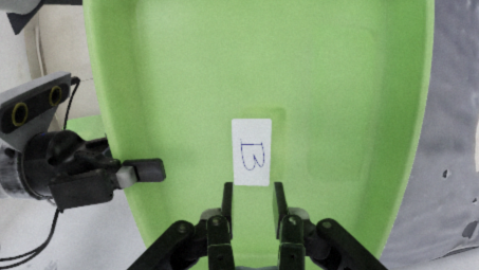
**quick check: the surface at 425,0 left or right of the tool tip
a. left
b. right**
b.

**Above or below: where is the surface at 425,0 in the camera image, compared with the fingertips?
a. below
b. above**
b.

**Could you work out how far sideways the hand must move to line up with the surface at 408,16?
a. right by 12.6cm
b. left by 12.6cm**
a.

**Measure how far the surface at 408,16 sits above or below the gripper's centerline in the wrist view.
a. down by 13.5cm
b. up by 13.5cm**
b.

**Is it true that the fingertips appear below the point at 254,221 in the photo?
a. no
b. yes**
a.

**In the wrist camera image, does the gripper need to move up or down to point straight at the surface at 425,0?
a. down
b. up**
b.

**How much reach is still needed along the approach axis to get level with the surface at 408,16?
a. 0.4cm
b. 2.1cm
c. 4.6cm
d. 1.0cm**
c.

